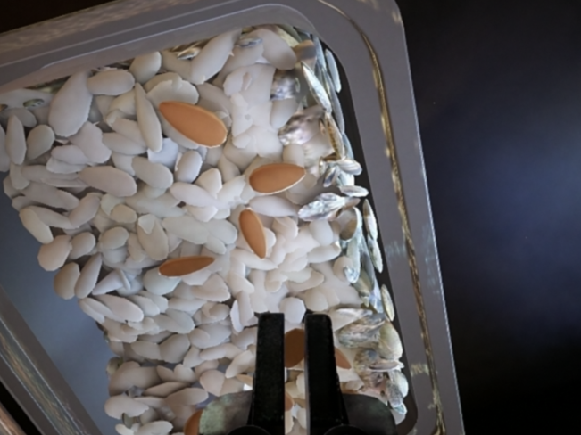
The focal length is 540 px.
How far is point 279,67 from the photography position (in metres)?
0.13

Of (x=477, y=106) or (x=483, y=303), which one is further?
(x=483, y=303)

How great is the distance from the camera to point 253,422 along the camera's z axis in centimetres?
11.9

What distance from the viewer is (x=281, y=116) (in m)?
0.14

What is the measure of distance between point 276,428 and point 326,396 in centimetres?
1.3

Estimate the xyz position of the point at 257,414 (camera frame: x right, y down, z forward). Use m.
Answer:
(-0.007, 0.043, 0.120)

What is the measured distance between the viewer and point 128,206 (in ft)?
0.52

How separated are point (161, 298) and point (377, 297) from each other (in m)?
0.08

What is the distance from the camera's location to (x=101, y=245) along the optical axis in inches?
6.74

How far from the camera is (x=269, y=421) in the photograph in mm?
118

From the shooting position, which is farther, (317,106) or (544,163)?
(544,163)

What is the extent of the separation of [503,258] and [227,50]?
0.15 metres

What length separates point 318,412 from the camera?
0.12 meters

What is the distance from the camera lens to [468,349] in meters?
0.25

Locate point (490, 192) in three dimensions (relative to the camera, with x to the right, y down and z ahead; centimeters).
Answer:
(7.7, -0.9, 20.8)

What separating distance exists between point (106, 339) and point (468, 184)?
148 millimetres

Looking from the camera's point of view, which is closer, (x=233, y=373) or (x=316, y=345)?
(x=316, y=345)
